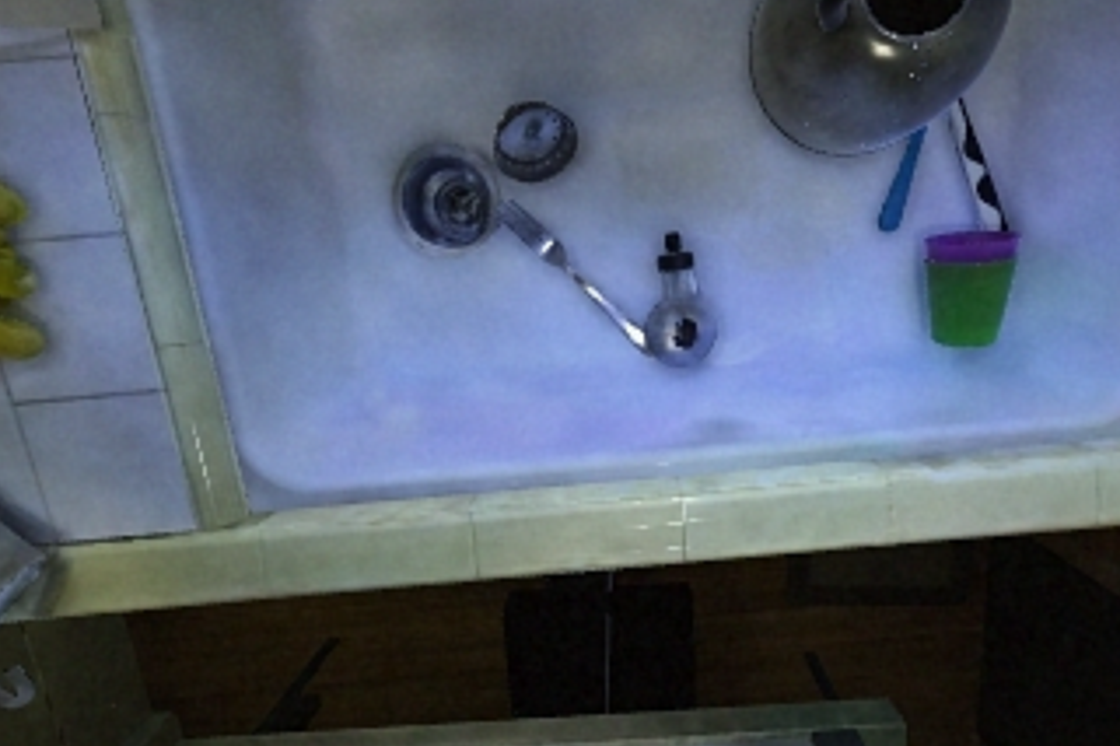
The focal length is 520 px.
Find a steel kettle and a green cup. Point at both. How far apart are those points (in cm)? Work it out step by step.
Steel kettle: pixel (922, 12), depth ≈ 47.0 cm
Green cup: pixel (964, 313), depth ≈ 48.1 cm
Difference across the image ≈ 27.5 cm
Depth difference = 48.1 - 47.0 = 1.1 cm
Total distance = √(difference across the image² + depth difference²) = √(27.5² + 1.1²) = 27.5 cm
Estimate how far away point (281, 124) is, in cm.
45.7
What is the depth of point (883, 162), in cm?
51.1
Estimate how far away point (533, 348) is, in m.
0.551
